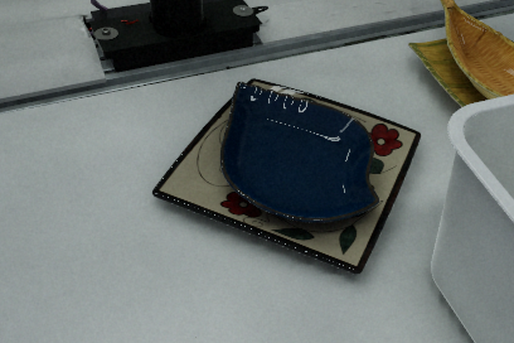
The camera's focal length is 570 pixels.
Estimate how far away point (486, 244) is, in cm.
39.9
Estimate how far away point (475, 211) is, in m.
0.401
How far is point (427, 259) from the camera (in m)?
0.535
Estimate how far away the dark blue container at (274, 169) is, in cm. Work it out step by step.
Actual size: about 15.0 cm
Edge pixels: (223, 138), (368, 178)
Size in the image = sqrt((368 - 223)^2 + (178 - 138)^2) = 150 px
Depth = focal length * actual size / size in the image = 570 * 15.0 / 150 = 57.0 cm
